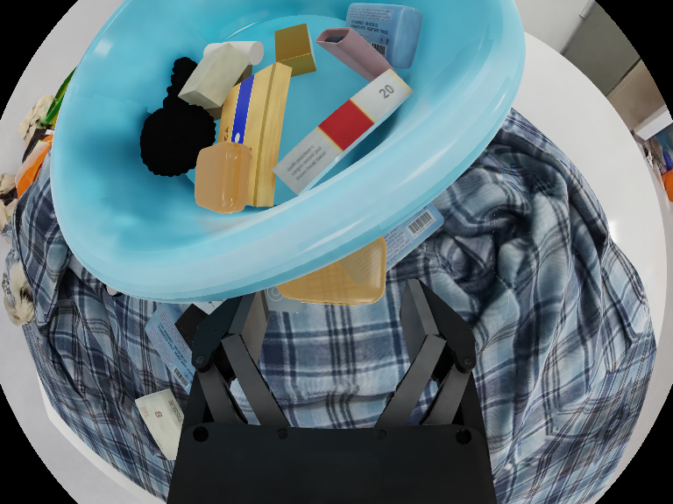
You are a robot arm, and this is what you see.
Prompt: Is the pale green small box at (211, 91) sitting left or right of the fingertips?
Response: My answer: left.

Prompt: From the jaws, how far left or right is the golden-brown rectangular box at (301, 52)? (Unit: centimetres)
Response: About 2.6 centimetres to the left, I think.

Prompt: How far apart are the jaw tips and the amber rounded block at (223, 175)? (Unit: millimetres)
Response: 87 millimetres from the fingertips.

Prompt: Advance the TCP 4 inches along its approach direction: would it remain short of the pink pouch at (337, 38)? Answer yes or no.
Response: no

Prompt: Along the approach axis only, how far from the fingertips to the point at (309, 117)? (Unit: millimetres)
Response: It's 103 millimetres.

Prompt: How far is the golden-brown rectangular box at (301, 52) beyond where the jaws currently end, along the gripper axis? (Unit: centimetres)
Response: I'd say 10.8 centimetres.

